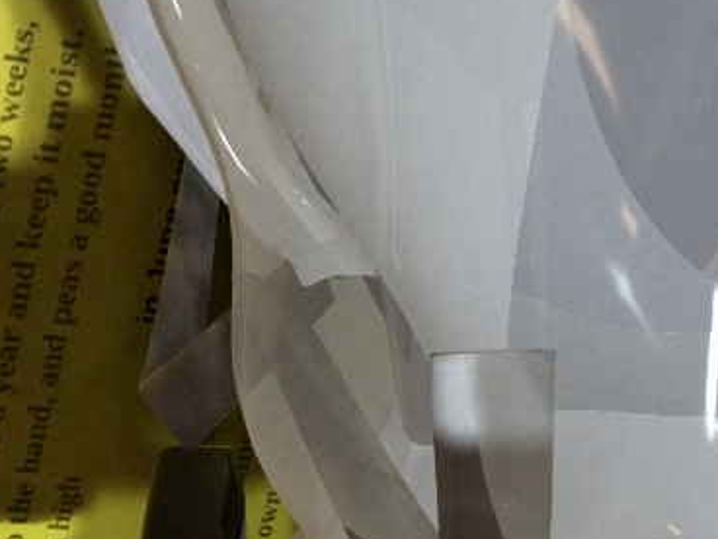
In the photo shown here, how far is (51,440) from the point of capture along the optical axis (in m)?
0.183

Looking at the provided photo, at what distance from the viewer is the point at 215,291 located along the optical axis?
183mm

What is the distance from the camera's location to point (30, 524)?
186mm

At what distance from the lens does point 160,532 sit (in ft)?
0.460

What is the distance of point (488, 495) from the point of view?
0.412 ft

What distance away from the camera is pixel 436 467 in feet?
0.410

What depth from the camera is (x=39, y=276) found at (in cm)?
17.6

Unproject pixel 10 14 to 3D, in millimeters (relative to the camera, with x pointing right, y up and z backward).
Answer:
(-33, 24, -164)

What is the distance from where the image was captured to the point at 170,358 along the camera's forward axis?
15.6 centimetres

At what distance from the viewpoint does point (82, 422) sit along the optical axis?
0.184 meters
